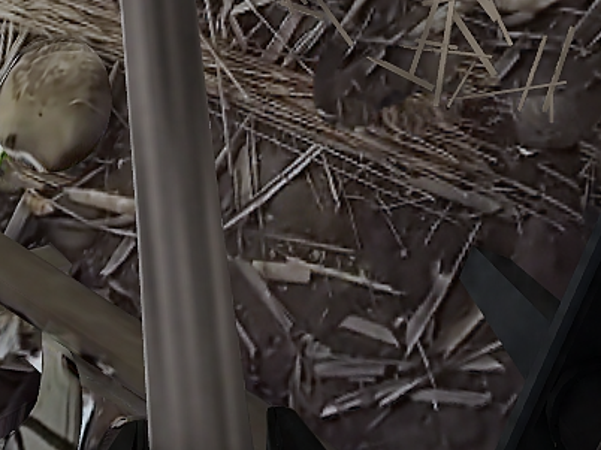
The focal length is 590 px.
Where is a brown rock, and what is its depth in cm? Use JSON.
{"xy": [74, 109], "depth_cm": 70.8}
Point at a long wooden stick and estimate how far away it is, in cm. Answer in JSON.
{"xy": [190, 356], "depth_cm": 8.1}
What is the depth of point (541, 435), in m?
0.316
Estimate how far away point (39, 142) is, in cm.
73.2
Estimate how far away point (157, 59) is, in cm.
8.2
